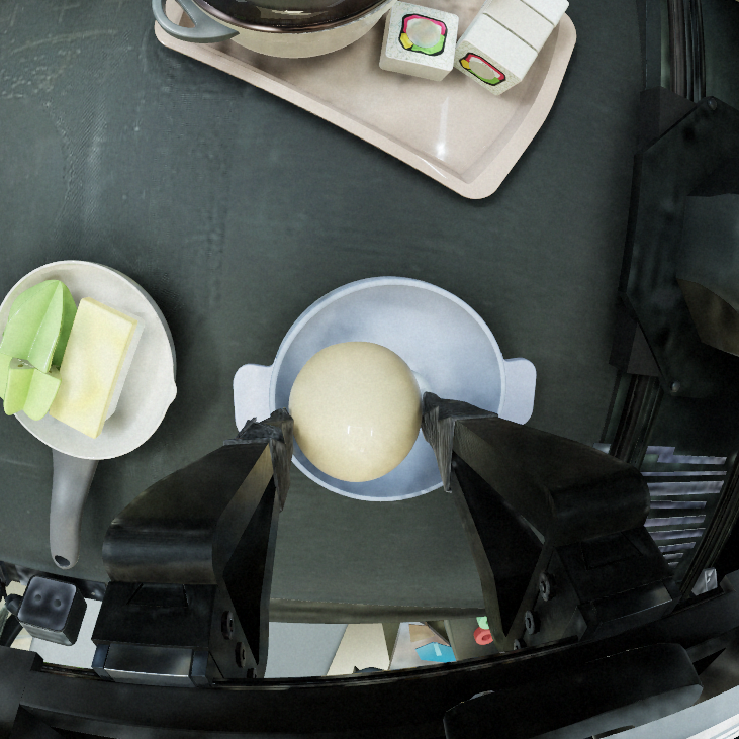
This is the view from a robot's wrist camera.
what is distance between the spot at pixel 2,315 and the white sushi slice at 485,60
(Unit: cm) About 30.0 cm.
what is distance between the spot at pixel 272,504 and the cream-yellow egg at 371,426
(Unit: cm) About 3.3 cm.
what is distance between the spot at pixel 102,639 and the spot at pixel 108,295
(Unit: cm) About 23.7 cm.
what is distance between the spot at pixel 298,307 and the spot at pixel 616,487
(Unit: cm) About 22.1 cm.
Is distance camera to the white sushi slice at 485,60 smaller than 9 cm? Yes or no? No.
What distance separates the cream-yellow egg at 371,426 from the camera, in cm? About 12.4 cm.
